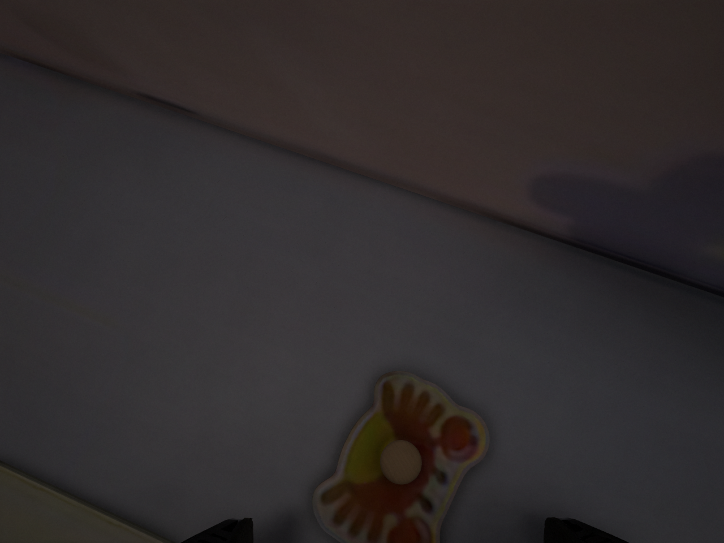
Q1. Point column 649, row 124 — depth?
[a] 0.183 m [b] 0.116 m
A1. b

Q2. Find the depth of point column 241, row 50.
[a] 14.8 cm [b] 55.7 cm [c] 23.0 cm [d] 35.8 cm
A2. a

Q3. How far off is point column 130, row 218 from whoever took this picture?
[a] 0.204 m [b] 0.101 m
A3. a

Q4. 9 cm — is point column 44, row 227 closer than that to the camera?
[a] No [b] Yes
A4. a

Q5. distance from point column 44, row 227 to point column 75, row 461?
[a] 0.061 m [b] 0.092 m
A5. b

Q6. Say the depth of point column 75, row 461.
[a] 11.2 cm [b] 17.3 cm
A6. b

